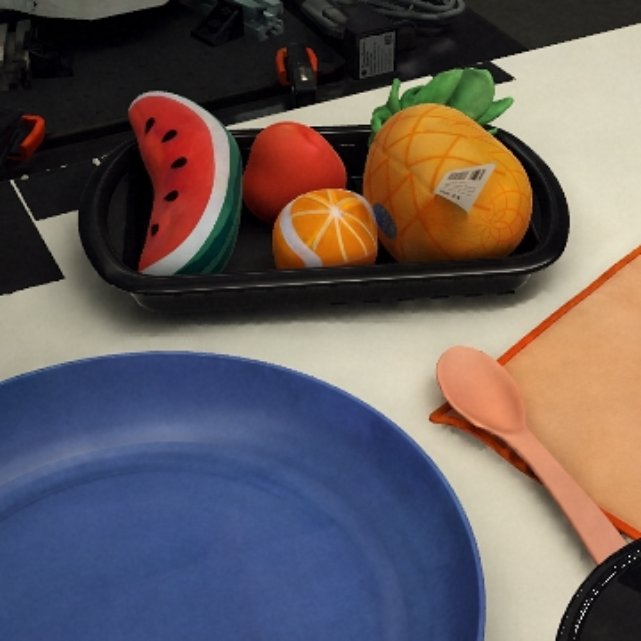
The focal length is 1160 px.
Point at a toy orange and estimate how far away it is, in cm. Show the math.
Pixel: (326, 225)
Edge pixels: (272, 231), (375, 225)
Size in pixels = sqrt((375 - 272)^2 + (231 - 225)^2) = 103 px
Real size: about 5.2 cm
Distance from the camera = focal length * real size / size in pixels = 1160 * 5.2 / 103 = 58.6 cm
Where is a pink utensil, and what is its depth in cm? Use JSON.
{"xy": [481, 397], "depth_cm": 53.0}
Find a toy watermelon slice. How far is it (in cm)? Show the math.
Pixel: (194, 239)
Edge pixels: (153, 184), (241, 178)
Size in pixels = sqrt((241 - 153)^2 + (184 - 178)^2) = 88 px
Real size: about 4.5 cm
Distance from the camera = focal length * real size / size in pixels = 1160 * 4.5 / 88 = 59.3 cm
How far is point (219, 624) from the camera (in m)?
0.430
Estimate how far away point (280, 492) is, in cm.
48.3
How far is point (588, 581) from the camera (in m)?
0.352
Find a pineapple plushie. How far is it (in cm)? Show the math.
Pixel: (437, 161)
Edge pixels: (365, 169), (517, 161)
Size in pixels = sqrt((517 - 365)^2 + (169 - 161)^2) = 152 px
Real size: about 7.9 cm
Distance from the camera = focal length * real size / size in pixels = 1160 * 7.9 / 152 = 60.3 cm
